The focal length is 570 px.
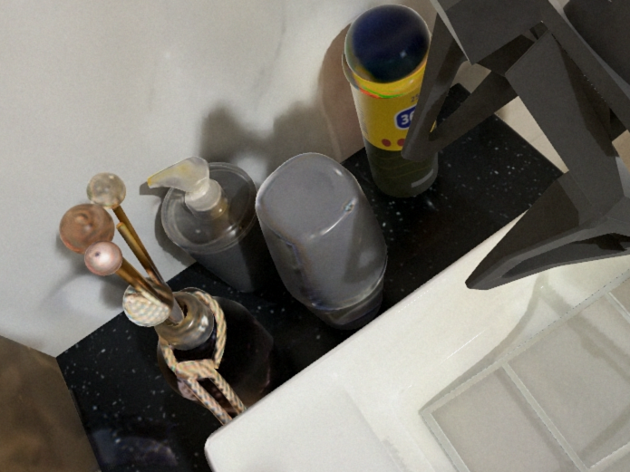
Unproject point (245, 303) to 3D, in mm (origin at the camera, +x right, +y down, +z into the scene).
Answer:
(-66, 64, 538)

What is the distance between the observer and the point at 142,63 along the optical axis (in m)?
0.368

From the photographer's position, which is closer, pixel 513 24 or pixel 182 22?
pixel 513 24

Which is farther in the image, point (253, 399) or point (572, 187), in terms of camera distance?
point (253, 399)

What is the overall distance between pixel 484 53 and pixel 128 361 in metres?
0.469

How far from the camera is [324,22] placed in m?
0.431

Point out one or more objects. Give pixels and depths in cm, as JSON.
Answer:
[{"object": "reed diffuser bottle", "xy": [244, 357], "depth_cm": 40.1}, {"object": "grey container", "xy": [326, 236], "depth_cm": 34.1}]

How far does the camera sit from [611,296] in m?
0.377

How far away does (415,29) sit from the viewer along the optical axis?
396mm

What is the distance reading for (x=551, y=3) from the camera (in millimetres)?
203

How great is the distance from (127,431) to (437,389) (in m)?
0.275

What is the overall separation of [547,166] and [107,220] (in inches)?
16.66

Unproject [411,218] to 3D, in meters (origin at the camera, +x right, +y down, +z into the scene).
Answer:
(0.092, -0.017, 0.543)

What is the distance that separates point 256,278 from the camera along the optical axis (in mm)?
509

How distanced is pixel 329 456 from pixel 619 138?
0.968 m

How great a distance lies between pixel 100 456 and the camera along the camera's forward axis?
50.1 cm

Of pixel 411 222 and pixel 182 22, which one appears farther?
pixel 411 222

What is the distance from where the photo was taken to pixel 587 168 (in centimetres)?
18.5
